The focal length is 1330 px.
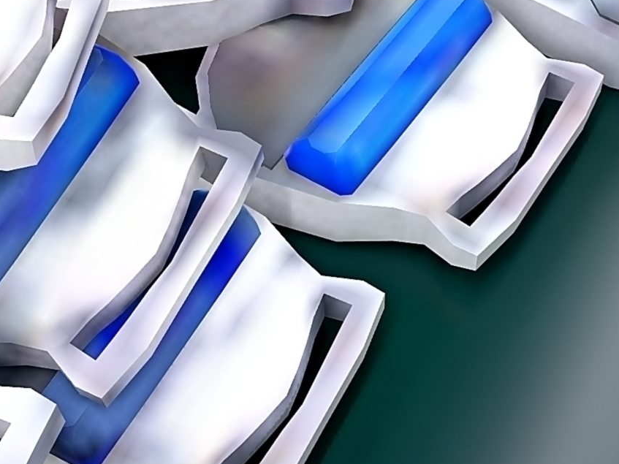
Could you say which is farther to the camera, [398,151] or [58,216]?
[398,151]

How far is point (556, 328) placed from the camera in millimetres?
207

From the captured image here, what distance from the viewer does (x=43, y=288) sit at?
0.18 metres

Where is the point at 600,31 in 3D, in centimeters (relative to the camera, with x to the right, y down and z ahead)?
(5.0, -3.4, 22.8)

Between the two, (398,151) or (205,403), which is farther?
(398,151)

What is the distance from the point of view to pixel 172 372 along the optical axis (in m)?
0.19

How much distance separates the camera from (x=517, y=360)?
20.4 cm

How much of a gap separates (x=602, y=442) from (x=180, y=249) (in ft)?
0.22

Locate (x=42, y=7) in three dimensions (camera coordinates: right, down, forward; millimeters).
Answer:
(-37, -32, 185)

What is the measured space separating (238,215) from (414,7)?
52mm

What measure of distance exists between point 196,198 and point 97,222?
0.061 feet

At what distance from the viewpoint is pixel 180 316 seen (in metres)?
0.19

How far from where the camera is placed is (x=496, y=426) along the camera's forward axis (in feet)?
0.65

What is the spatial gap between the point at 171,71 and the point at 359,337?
7.3 cm

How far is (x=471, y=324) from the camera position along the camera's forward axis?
208 millimetres

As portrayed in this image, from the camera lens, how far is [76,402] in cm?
18.1

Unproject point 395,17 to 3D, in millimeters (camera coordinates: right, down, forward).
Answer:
(15, -37, 231)

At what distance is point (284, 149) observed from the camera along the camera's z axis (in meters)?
0.21

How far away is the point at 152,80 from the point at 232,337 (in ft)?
0.13

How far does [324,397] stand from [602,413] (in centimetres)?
4.2

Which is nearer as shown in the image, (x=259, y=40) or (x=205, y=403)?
(x=205, y=403)
